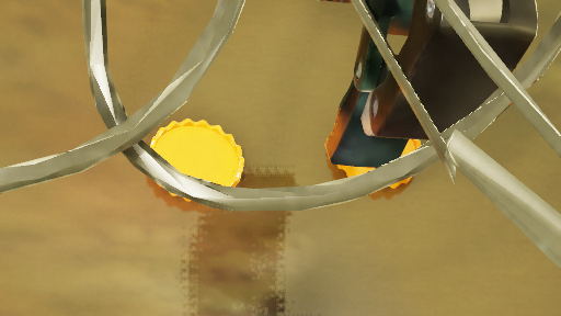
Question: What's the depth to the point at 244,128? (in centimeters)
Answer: 57.1 centimetres

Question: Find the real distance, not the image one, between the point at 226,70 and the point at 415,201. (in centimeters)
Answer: 8.2 centimetres

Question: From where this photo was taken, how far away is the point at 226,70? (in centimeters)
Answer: 58.7 centimetres

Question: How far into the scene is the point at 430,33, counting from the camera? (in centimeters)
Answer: 41.6 centimetres

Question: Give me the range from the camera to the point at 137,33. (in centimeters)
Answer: 58.9 centimetres

